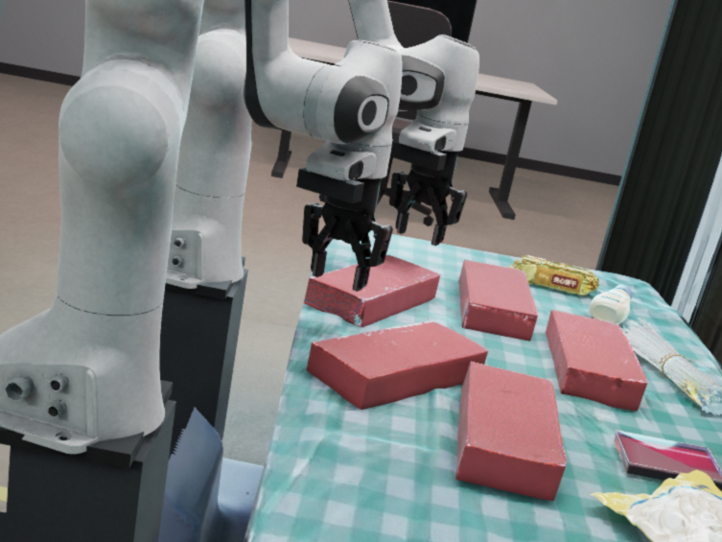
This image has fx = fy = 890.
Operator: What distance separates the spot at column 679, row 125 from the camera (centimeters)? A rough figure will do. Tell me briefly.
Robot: Looks like 221 centimetres.
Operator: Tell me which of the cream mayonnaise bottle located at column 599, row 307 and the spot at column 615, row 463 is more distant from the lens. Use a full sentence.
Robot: I'd go with the cream mayonnaise bottle located at column 599, row 307.
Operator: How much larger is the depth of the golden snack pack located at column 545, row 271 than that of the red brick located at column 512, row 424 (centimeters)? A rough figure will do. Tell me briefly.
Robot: Roughly 66 centimetres.
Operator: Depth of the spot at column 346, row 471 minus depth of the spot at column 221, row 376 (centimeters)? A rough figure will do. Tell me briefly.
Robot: I'd say -48 centimetres.
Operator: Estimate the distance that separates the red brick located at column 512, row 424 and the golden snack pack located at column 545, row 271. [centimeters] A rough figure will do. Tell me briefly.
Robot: 71 centimetres or so.
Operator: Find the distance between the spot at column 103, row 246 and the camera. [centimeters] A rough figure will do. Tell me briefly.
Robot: I'd say 87 centimetres.
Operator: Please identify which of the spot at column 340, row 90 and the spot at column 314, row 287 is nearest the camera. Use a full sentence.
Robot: It looks like the spot at column 340, row 90 is nearer.
